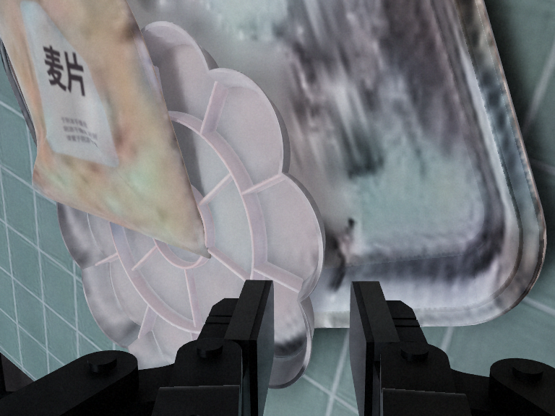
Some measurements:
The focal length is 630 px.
sensor-to-point (263,14) distance = 23.2 cm
estimated depth of point (496,136) = 17.7 cm
nearest pick (point (168,351), point (250,376)) = point (250,376)
point (263,14) distance from point (250,376) = 15.0 cm
